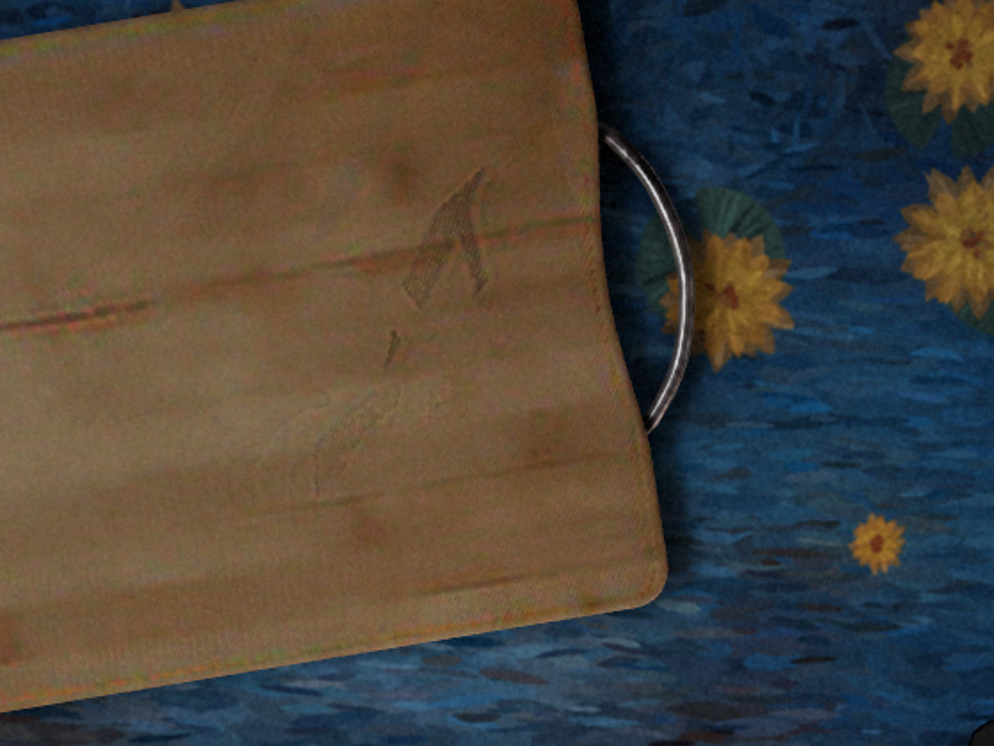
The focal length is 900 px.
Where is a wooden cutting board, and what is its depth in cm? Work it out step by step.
Location: (252, 327)
Opposite edges: (130, 17), (239, 673)
Span in pixels = √((239 − 130)² + (673 − 17)²) = 665 px
Actual span ≈ 23.4 cm
Depth = focal length × actual span ÷ span in pixels = 900 × 23.4 ÷ 665 = 31.7 cm
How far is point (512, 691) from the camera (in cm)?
34.3
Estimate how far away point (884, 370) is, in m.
0.336
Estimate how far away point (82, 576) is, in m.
0.322
